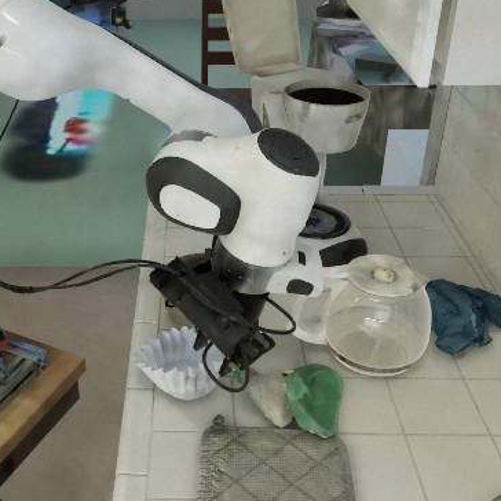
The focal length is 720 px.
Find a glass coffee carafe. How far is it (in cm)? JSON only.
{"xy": [368, 321], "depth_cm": 99.8}
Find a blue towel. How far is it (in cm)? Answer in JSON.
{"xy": [452, 303], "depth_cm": 114.8}
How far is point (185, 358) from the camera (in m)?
1.089
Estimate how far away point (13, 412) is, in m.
1.245
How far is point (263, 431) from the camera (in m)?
0.950
